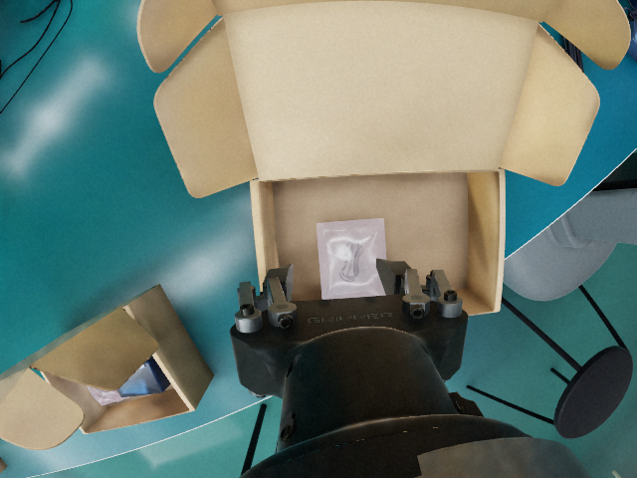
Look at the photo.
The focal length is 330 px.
From the camera's point of view, which is nearer: the spot at <419, 167> or the stool near <612, 363>?
=> The spot at <419, 167>.
How far does the brown cardboard box near <128, 338> lie from the point of view of this shot?
=> Around 18.4 cm.
What's the z-distance of the spot at <546, 280> from the camera?
=> Around 75.8 cm.
How much distance separates the camera from the spot at <438, 157>?
=> Around 18.4 cm.
What's nearer the camera in this picture, the spot at <127, 211> or the spot at <243, 43>?
=> The spot at <243, 43>.
So how far away from us is the spot at <336, 84> in this picture?
=> Around 14.9 cm.
